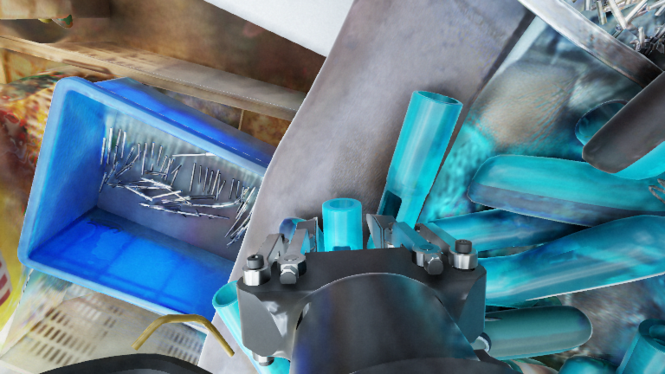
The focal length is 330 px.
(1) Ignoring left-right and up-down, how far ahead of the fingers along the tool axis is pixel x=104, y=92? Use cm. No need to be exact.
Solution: About 21 centimeters, forward only.
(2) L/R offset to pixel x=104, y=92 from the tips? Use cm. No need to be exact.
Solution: That's 29 centimeters left.
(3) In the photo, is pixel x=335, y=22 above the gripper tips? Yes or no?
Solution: Yes.
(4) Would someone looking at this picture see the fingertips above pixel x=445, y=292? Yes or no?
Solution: Yes.
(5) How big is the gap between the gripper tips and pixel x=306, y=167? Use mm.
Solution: The gap is 46 millimeters.
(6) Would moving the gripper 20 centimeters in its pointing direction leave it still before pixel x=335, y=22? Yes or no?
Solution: yes
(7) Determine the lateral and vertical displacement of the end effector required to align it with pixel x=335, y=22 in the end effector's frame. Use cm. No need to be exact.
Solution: Go 1 centimeter right and 23 centimeters up.
